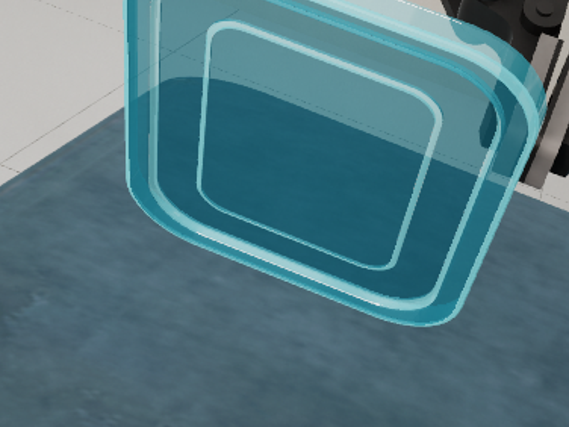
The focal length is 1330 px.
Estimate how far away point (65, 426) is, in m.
0.489
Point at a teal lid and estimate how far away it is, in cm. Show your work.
Location: (241, 103)
Edge pixels: (124, 51), (507, 204)
Apparent span = sqrt((507 - 124)^2 + (204 - 51)^2) = 412 px
Actual span: about 11.7 cm
Distance = focal length * actual span / apparent span = 1330 * 11.7 / 412 = 37.8 cm
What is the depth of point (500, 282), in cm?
72.9
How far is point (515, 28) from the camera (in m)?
0.379
